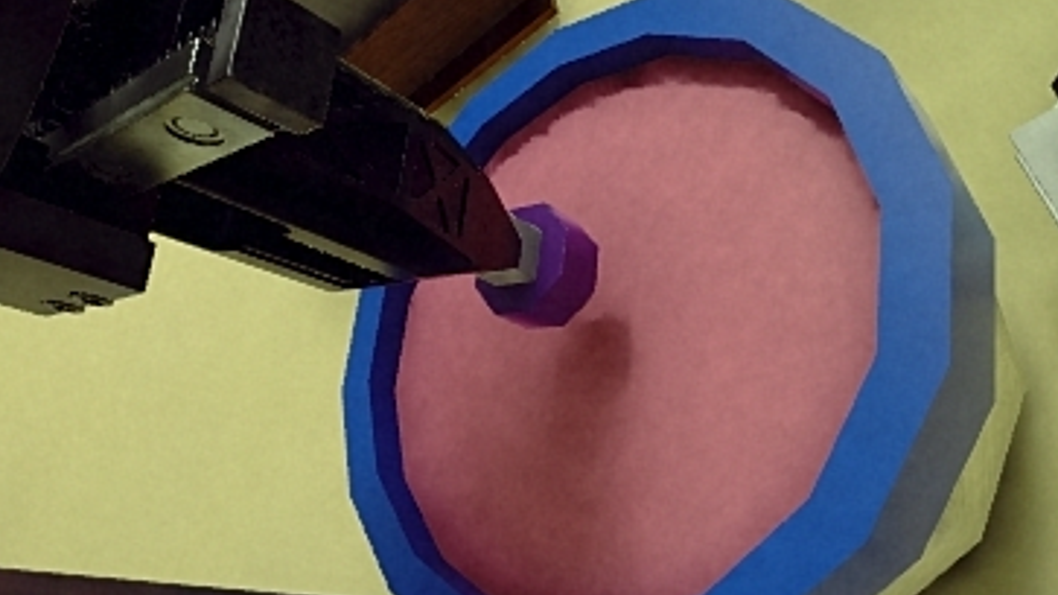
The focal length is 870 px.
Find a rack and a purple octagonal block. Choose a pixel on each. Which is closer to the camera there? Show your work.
Rack: pixel (502, 1), depth: about 36.4 cm
Purple octagonal block: pixel (552, 301), depth: about 17.9 cm
Comparison: 17.9 < 36.4
Closer: purple octagonal block
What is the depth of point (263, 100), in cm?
7.9
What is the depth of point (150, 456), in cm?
49.3
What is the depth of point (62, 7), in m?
0.092
